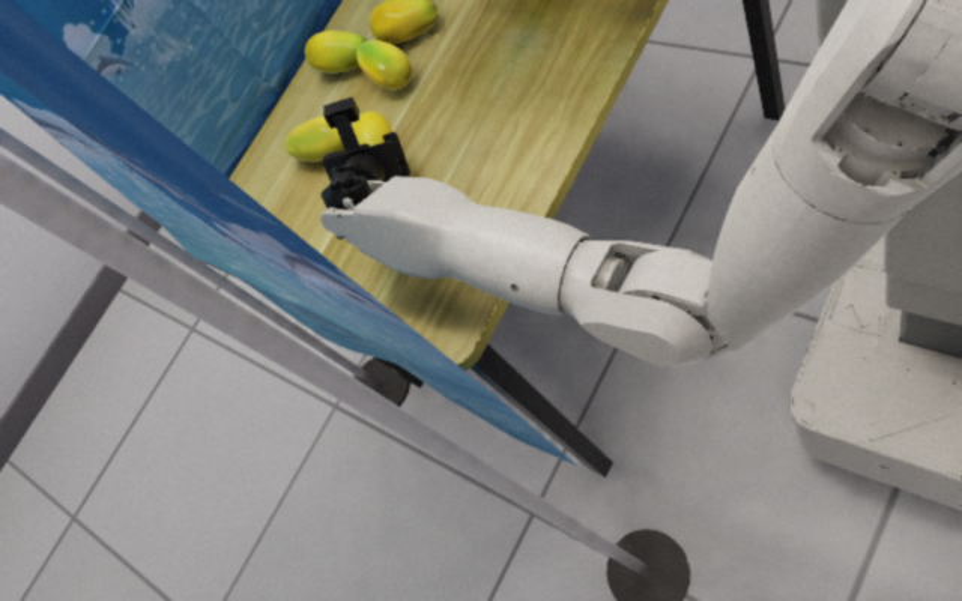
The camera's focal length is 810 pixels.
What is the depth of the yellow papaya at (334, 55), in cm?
133.1
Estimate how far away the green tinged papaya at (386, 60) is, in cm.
127.3
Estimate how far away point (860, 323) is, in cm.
134.8
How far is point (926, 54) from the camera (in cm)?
44.9
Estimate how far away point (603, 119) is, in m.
1.138
